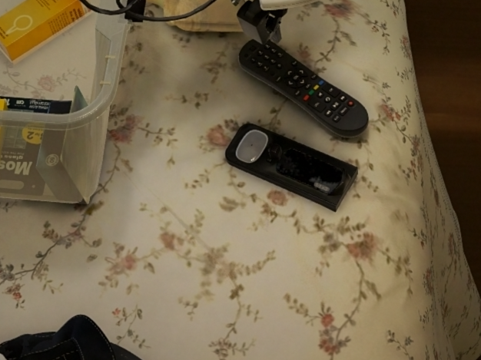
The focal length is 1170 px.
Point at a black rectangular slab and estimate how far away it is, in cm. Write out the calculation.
Location: (304, 164)
Edges: (232, 138), (347, 190)
Size in pixels = sqrt((347 - 232)**2 + (190 - 138)**2) = 126 px
True size ~ 15.2 cm
Depth = focal length * true size / size in pixels = 1170 * 15.2 / 126 = 141.1 cm
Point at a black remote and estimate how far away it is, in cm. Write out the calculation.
Location: (305, 81)
Edges: (294, 102), (314, 73)
Size in pixels = sqrt((314 - 294)**2 + (102 - 73)**2) = 35 px
True size ~ 4.4 cm
Depth = focal length * true size / size in pixels = 1170 * 4.4 / 35 = 147.1 cm
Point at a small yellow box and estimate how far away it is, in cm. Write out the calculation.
Location: (51, 16)
Edges: (26, 0), (50, 36)
Size in pixels = sqrt((50 - 26)**2 + (36 - 0)**2) = 43 px
True size ~ 5.6 cm
Depth = focal length * true size / size in pixels = 1170 * 5.6 / 43 = 152.4 cm
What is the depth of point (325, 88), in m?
1.396
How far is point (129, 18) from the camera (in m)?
1.196
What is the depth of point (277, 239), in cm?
131.7
